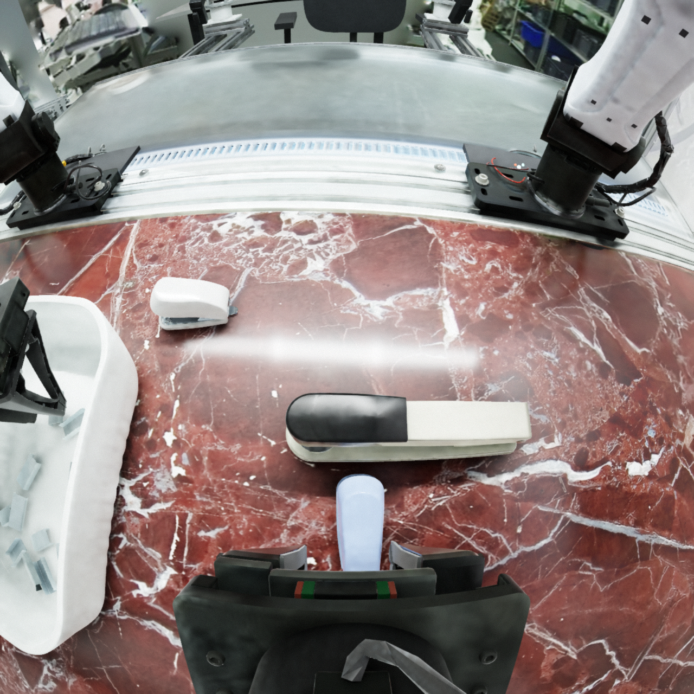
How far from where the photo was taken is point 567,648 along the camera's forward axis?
0.151m

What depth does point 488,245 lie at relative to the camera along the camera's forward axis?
11.82 inches

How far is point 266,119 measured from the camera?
1.301 feet

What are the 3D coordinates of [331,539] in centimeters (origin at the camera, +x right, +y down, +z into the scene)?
(-1.0, 11.9, 19.7)

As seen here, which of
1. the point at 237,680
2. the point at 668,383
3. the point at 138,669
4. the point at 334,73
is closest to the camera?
the point at 237,680

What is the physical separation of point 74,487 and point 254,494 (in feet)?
0.367

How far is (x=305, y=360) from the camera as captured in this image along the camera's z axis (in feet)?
0.817

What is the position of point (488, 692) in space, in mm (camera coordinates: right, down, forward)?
(46, 112, 68)

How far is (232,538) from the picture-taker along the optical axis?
195 mm

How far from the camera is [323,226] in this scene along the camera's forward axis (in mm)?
306

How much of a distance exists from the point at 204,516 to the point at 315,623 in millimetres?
157

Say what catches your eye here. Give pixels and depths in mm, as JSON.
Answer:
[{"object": "white small stapler", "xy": [185, 305], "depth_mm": 233}, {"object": "blue small stapler", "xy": [365, 505], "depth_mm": 171}, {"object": "grey staples", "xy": [14, 521], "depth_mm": 170}]

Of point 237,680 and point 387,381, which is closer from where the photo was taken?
point 237,680

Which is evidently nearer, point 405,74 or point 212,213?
point 212,213

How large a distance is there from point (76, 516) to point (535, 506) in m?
0.286

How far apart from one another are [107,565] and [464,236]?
0.400 metres

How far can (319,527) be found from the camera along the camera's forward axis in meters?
0.200

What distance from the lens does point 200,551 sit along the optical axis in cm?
18.9
